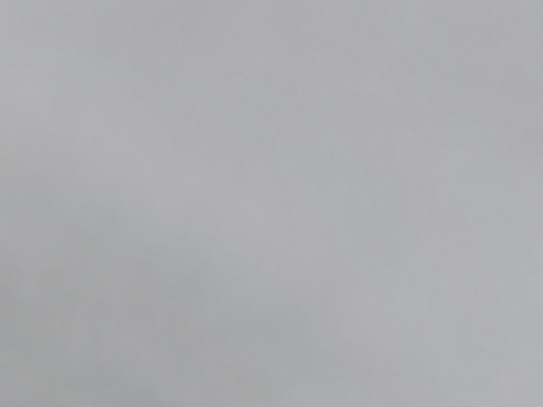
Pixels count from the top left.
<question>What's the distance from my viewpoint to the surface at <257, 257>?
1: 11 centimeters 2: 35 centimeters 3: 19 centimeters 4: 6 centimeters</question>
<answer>2: 35 centimeters</answer>
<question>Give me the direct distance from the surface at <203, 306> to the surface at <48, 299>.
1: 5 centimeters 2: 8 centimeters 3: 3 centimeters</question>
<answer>1: 5 centimeters</answer>
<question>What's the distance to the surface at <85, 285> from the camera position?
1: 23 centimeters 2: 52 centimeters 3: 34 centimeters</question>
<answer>3: 34 centimeters</answer>
